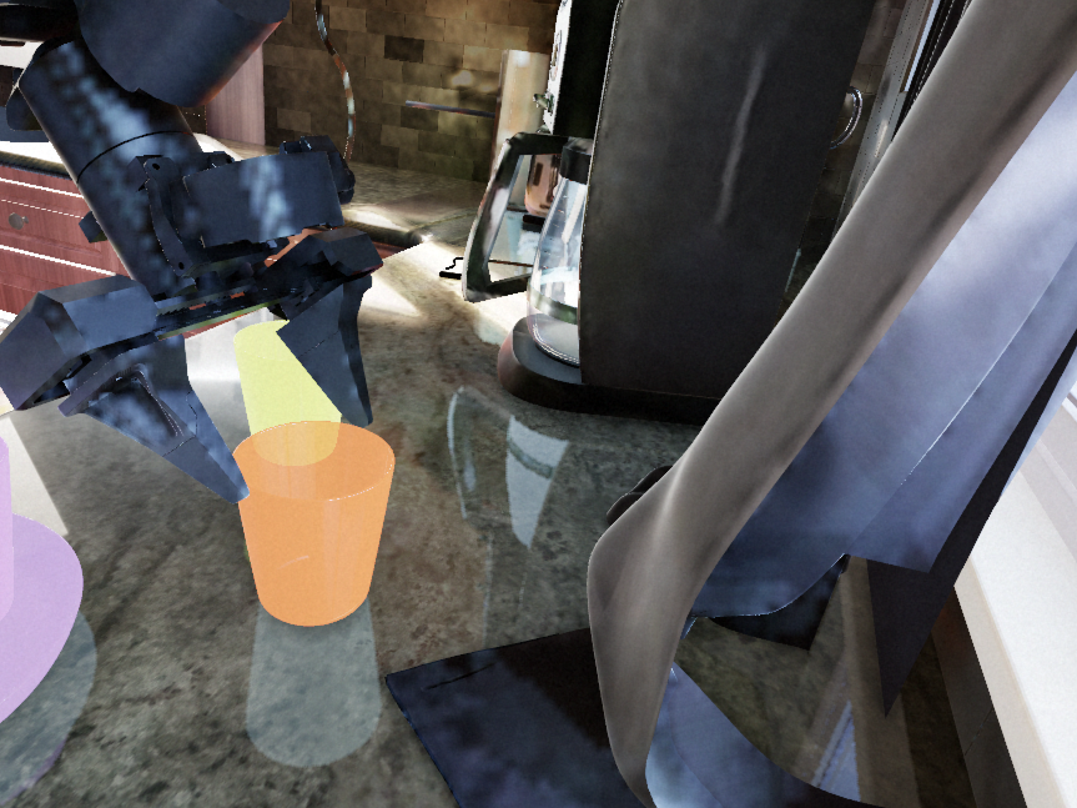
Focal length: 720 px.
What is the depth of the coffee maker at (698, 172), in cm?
54.3
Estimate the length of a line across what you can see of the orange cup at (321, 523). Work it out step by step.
Physical span ~ 10.4 cm
Edges: (309, 421), (333, 621)
Span in the image = sqrt((333 - 309)**2 + (621 - 421)**2) = 201 px
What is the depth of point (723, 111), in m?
0.518
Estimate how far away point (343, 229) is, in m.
0.392
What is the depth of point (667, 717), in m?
0.329
